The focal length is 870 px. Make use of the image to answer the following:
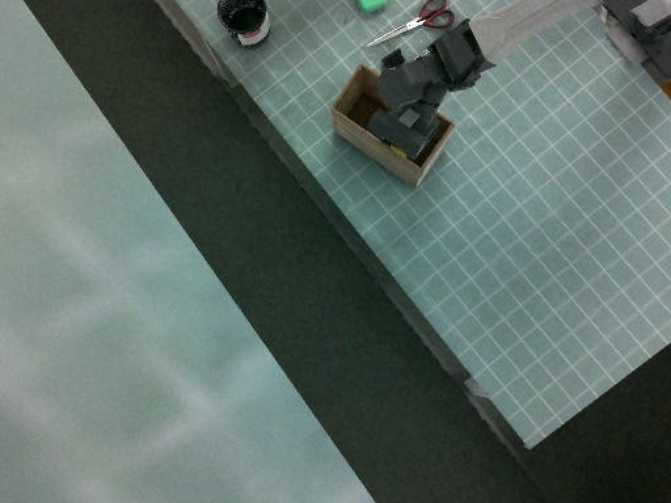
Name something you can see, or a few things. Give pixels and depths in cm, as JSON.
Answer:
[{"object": "red handled scissors", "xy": [422, 13], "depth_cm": 162.4}, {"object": "black mesh pen holder", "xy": [249, 18], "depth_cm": 165.0}]

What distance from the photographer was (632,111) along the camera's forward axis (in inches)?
62.29

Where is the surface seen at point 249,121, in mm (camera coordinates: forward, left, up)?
(2356, 234, 355)

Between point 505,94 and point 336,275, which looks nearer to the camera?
point 505,94

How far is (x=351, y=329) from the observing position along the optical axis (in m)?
2.31

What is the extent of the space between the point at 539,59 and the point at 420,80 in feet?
1.37

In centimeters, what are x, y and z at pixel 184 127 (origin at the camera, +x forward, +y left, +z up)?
(241.4, 42.2, 34.5)

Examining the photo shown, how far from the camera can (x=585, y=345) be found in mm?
1528

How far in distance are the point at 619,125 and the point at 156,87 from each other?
135.2cm

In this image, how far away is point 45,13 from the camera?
248.8 cm

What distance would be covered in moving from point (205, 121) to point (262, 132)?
20.1 centimetres

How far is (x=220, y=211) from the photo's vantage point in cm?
237.3

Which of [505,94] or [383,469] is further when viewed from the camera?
[383,469]

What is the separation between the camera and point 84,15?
2480 millimetres

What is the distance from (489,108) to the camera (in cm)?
160.0

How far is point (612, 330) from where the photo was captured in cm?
152.9

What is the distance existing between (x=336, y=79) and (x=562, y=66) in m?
0.42

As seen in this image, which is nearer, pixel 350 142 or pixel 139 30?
pixel 350 142
